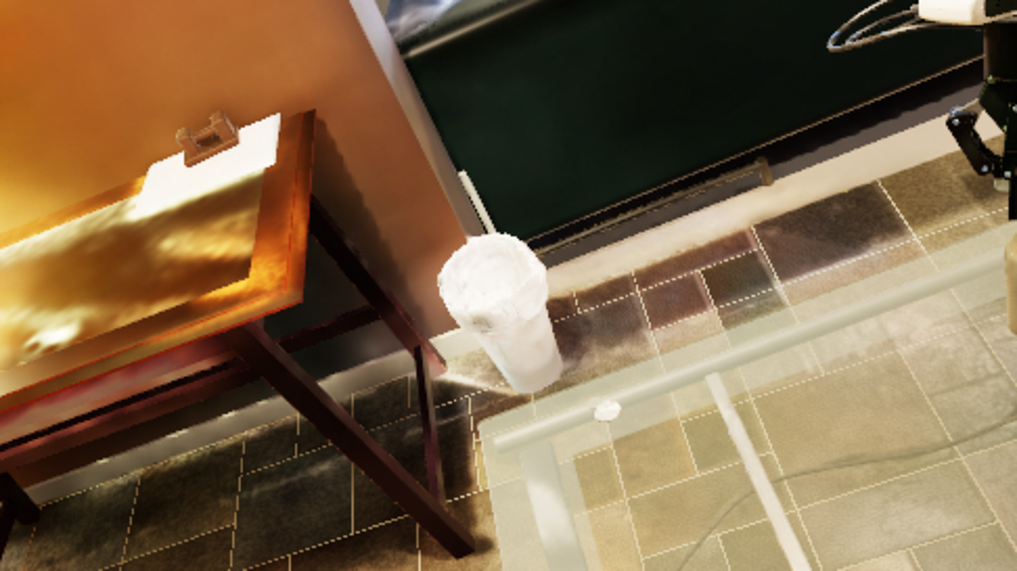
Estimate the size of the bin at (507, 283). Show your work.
Physical size: about 36.0 cm
Edge pixels: (462, 247), (560, 370)
Size in pixels = sqrt((560 - 462)^2 + (370 - 247)^2) = 157 px
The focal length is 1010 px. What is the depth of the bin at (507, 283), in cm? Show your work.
Depth = focal length * physical size / size in pixels = 1010 * 36.0 / 157 = 231.6 cm
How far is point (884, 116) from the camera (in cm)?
259.7
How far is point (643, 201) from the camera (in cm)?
270.5
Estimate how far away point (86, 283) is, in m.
1.843
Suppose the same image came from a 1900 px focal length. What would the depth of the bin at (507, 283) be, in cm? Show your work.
Depth = focal length * physical size / size in pixels = 1900 * 36.0 / 157 = 435.7 cm
